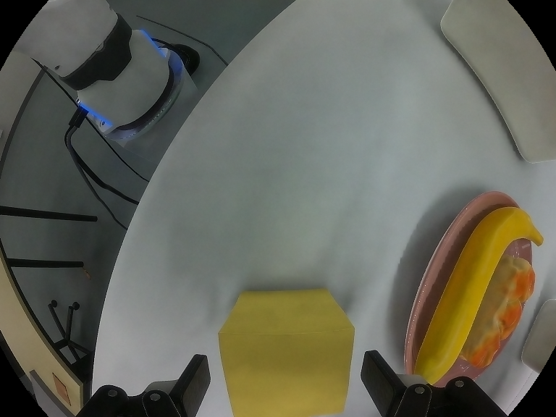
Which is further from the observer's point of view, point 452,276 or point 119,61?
point 119,61

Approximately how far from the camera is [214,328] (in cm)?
13.7

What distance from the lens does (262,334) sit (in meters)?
0.078

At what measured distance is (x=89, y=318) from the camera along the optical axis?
0.869m

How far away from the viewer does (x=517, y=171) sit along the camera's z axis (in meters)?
0.143

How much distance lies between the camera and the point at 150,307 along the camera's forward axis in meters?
0.139

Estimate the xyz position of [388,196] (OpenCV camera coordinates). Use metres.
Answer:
(0.081, -0.009, 0.143)

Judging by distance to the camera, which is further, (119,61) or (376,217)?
(119,61)

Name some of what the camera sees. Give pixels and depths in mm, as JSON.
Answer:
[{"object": "yellow banana", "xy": [476, 251], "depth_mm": 110}, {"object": "yellow cube", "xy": [306, 373], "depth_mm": 76}]

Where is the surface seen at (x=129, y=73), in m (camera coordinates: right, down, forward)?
(-0.203, -0.184, 0.200)

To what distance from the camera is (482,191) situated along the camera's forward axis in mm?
142

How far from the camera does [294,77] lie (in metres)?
0.150

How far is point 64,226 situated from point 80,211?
0.242 metres

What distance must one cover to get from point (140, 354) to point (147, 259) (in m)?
0.098

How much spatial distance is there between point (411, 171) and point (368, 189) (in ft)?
0.143

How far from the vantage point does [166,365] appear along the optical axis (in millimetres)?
134

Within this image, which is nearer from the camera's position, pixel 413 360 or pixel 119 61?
pixel 413 360

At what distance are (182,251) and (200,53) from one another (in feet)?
4.334
